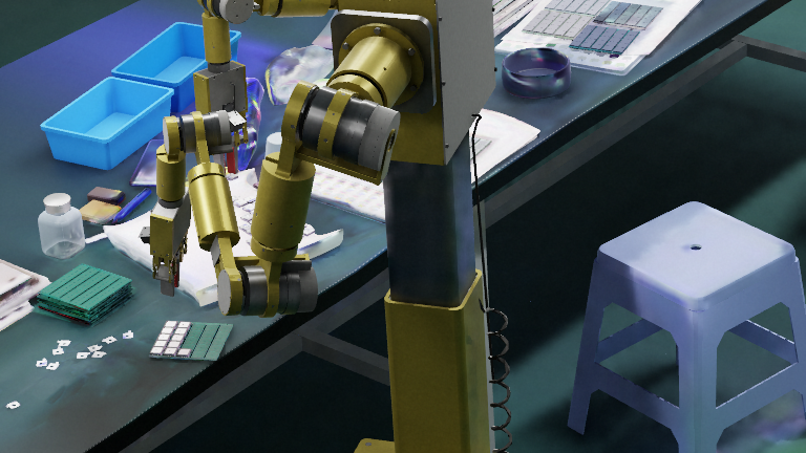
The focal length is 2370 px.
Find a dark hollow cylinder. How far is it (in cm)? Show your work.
Pixel: (545, 77)
Edge pixels: (501, 72), (570, 72)
Span in the image = 570 - 501 = 69 px
Real span ≈ 14.1 cm
Depth = focal length × real span / span in the image = 2370 × 14.1 / 69 = 484.3 cm
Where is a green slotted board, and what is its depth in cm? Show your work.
Pixel: (166, 346)
Edge pixels: (156, 338), (225, 342)
Span in the image = √((225 - 156)² + (342 - 338)²) = 69 px
Real span ≈ 12.0 cm
Depth = focal length × real span / span in the image = 2370 × 12.0 / 69 = 412.2 cm
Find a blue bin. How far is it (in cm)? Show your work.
Pixel: (119, 126)
Edge pixels: (58, 159), (161, 86)
Span in the image = √((161 - 58)² + (159 - 86)²) = 126 px
Real span ≈ 26.6 cm
Depth = focal length × real span / span in the image = 2370 × 26.6 / 126 = 500.3 cm
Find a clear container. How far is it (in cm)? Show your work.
Pixel: (60, 229)
Edge pixels: (56, 193), (65, 258)
Span in the image = √((65 - 56)² + (258 - 193)²) = 66 px
Real span ≈ 12.2 cm
Depth = focal length × real span / span in the image = 2370 × 12.2 / 66 = 438.1 cm
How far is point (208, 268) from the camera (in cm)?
421.9
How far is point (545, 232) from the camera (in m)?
5.891
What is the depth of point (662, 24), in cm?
507.7
